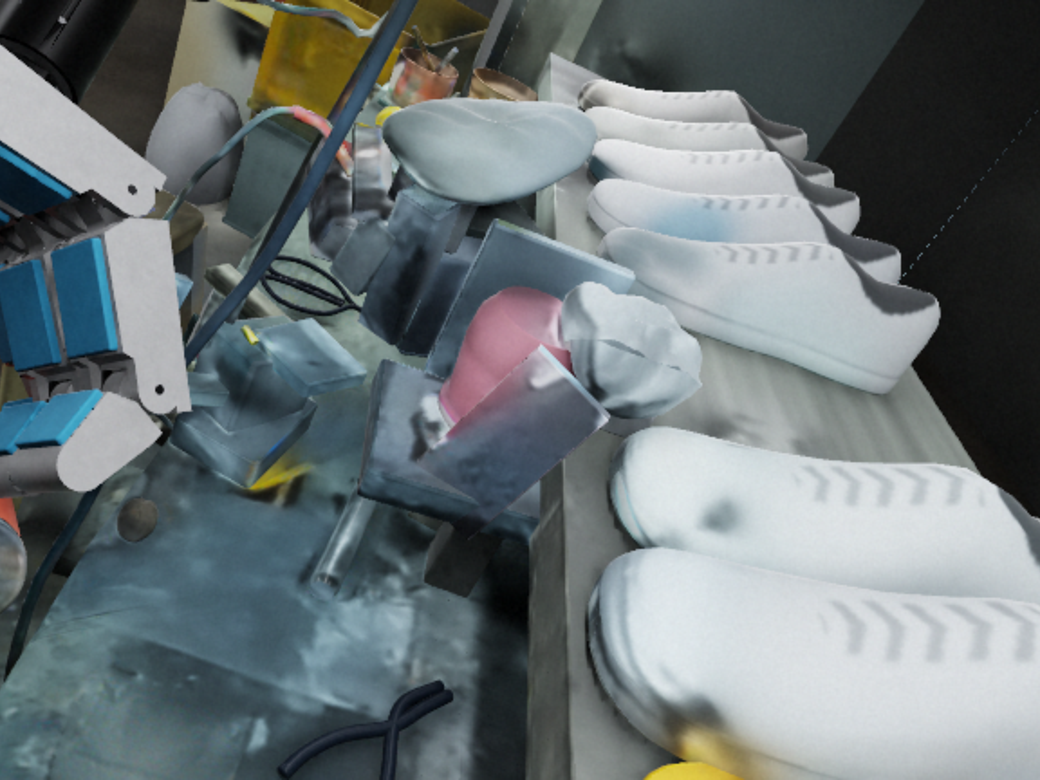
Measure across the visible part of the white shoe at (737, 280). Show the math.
Real span ≈ 27.0 cm
Opposite edges: (606, 234), (924, 346)
Span in the image = sqrt((924 - 606)^2 + (346 - 234)^2) = 337 px
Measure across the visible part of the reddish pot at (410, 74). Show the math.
Real span ≈ 9.7 cm
Opposite edges: (396, 61), (452, 89)
Span in the image = sqrt((452 - 396)^2 + (89 - 61)^2) = 63 px
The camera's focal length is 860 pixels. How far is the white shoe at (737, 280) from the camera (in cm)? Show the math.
Distance from the camera = focal length * real span / span in the image = 860 * 27.0 / 337 = 68.9 cm
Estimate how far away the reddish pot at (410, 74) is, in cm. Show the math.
Distance from the camera = focal length * real span / span in the image = 860 * 9.7 / 63 = 132.4 cm
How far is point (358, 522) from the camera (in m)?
0.619
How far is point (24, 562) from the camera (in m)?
0.259
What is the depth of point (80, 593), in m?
0.511
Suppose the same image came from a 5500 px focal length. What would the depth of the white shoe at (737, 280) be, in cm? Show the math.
Distance from the camera = focal length * real span / span in the image = 5500 * 27.0 / 337 = 440.7 cm
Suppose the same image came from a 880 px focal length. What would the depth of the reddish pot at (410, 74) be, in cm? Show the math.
Distance from the camera = focal length * real span / span in the image = 880 * 9.7 / 63 = 135.5 cm
